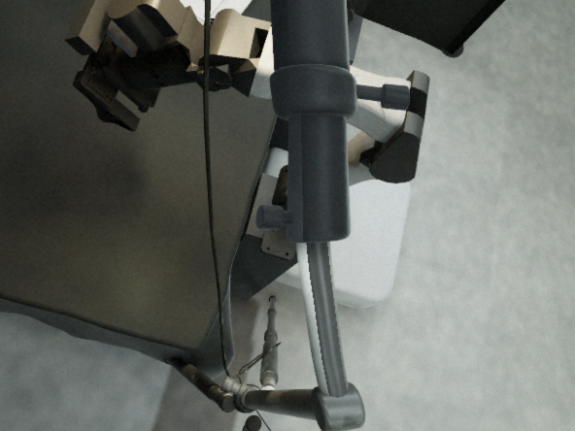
distance camera the light stand at [320, 168]
Use cm. No need to be exact. Format: JSON
=> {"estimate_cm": 26}
distance camera pixel [9, 86]
Use cm. No need to be exact. Format: JSON
=> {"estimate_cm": 88}
distance camera pixel [191, 49]
Use cm. No need to be exact. Format: JSON
=> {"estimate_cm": 52}
